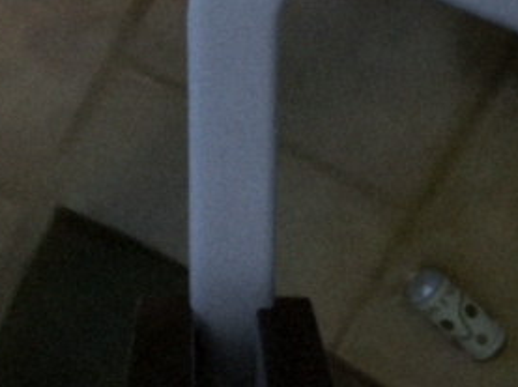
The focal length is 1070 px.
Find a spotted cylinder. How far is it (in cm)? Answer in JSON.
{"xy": [440, 292], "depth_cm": 95.2}
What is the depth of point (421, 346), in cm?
100.5
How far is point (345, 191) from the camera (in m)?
0.966
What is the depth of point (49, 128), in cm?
94.6
